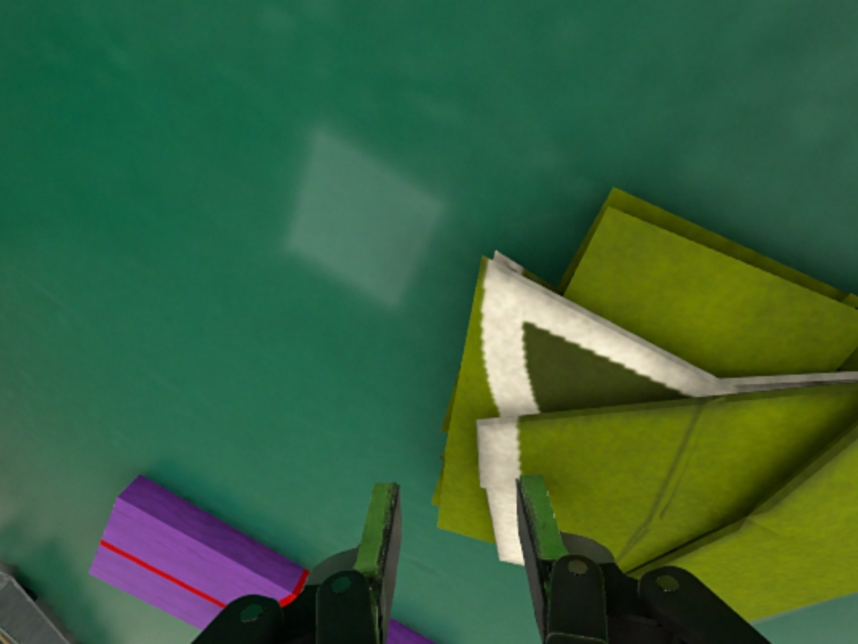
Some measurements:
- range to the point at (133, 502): 0.319 meters
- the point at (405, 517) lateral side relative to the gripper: Left
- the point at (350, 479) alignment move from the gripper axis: Left by 0.060 meters, down by 0.056 meters
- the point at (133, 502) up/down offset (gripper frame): Down by 0.100 meters
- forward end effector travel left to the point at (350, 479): 0.103 meters
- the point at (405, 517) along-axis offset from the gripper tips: 0.103 meters
